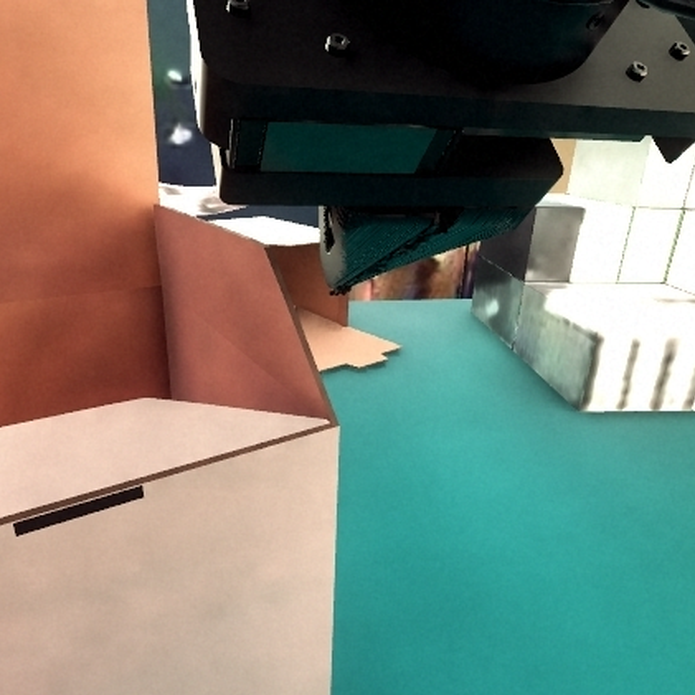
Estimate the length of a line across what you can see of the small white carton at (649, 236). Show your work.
Actual size ≈ 10.4 cm
Edge pixels: (642, 281), (655, 208)
Apparent size = √((655 - 642)² + (281 - 208)²) = 74 px
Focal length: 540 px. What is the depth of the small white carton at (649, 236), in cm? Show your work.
Distance = focal length × actual size / apparent size = 540 × 10.4 / 74 = 75.9 cm
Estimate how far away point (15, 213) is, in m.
0.205
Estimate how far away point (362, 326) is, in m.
0.915
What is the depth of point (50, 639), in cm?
10.5
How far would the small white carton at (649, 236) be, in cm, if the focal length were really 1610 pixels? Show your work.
Distance = focal length × actual size / apparent size = 1610 × 10.4 / 74 = 226.3 cm
